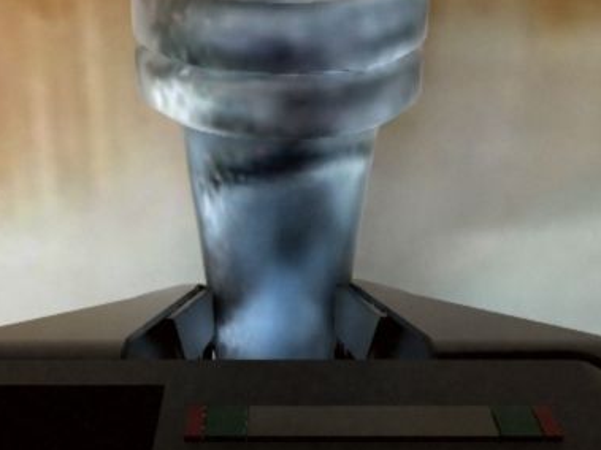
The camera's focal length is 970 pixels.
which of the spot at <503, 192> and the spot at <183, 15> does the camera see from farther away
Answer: the spot at <503, 192>
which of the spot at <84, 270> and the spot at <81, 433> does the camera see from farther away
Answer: the spot at <84, 270>
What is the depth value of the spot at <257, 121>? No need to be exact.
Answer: around 14 centimeters
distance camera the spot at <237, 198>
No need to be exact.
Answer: around 15 centimeters
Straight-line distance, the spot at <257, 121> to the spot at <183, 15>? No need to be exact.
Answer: around 2 centimeters
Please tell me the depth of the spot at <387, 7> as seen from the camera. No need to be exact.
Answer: around 13 centimeters
